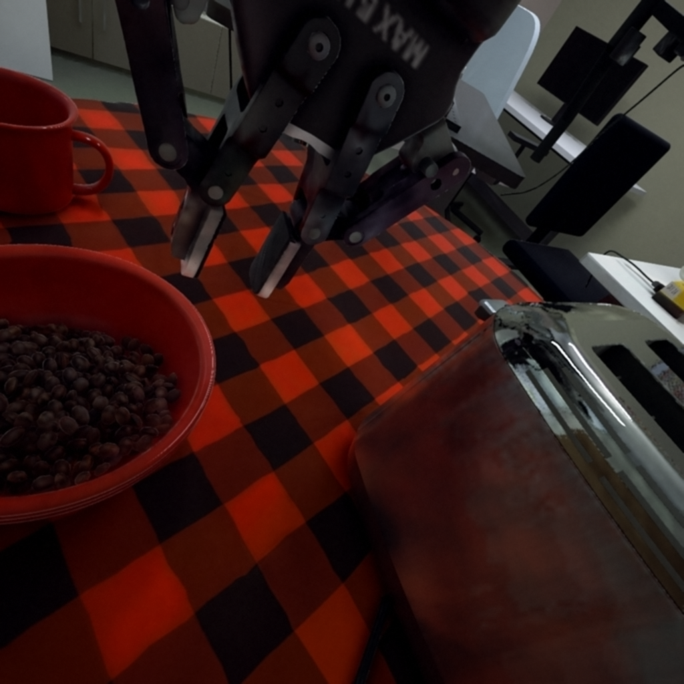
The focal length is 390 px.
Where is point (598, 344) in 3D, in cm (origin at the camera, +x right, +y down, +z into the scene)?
(11.8, 0.1, 18.1)

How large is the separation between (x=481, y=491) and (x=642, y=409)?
0.252 feet

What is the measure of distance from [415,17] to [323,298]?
31.6 centimetres

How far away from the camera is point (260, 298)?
1.263 ft

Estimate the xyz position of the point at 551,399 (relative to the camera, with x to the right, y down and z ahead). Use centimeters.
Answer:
(8.7, 2.4, 16.3)

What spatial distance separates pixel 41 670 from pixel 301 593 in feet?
0.412

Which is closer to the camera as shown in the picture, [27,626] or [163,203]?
[27,626]

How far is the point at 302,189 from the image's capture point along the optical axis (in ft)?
0.556

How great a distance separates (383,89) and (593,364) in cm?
13.6

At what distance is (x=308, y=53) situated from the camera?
0.110 m

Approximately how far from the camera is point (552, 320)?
7.19 inches

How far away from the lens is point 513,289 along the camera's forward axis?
648mm

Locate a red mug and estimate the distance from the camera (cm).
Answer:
(47, 168), 31.4 cm

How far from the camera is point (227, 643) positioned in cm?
20.7

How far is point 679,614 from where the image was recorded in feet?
0.419

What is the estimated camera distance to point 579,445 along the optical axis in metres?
0.153

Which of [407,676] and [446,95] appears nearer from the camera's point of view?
[446,95]

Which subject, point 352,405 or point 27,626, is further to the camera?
point 352,405
